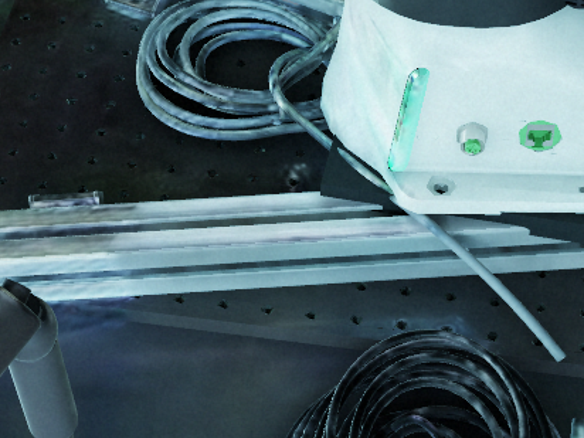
Input: How far is the coiled grey cable seen at (x=217, y=10) from where the picture was taken in mm? Number only.
Output: 1083
Input: please estimate depth for point (x=407, y=282)
[mm] Number only.
Output: 941
Input: Tell me the distance from the viewpoint to point (x=581, y=326). [mm] Number only.
Output: 920
Input: Range to point (x=170, y=187) in mm? Number only.
Output: 991
Input: Q: distance between the coiled grey cable seen at (x=217, y=10) and point (x=170, y=187) in mm? Number only.
Output: 153
Input: Along the viewing direction, how far away is point (x=464, y=379) in mm? Number only.
Output: 873
Input: What's the depth to point (x=336, y=99) in mm? Number only.
Output: 947
Input: Would you say point (x=416, y=302) or point (x=0, y=2) is farther from the camera?
Output: point (x=0, y=2)
